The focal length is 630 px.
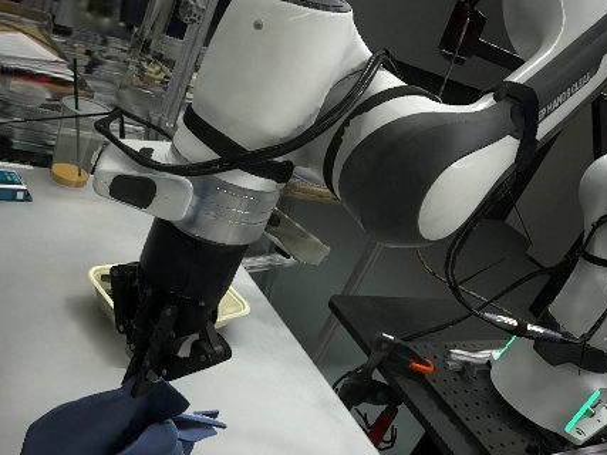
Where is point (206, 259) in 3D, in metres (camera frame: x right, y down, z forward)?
(-0.070, 0.023, 0.453)

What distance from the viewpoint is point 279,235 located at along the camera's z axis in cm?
50.4

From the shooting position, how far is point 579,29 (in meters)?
0.46

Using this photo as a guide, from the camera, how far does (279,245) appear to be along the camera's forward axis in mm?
515

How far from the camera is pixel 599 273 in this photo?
87.2cm

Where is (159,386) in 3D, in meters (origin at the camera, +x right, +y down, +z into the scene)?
(-0.133, 0.147, 0.576)

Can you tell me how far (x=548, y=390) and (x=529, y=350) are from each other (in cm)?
6.1

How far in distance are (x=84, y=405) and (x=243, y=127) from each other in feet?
0.92

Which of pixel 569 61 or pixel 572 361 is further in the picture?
pixel 572 361

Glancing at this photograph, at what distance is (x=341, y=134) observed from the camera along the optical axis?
1.404ft

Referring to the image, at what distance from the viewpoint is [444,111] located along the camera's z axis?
0.41m

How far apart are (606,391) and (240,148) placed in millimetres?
796

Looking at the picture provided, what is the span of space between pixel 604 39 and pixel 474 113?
123 mm

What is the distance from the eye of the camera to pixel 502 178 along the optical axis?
0.44 metres

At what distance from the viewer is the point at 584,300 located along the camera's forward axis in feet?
2.89

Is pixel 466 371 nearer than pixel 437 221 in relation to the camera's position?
No
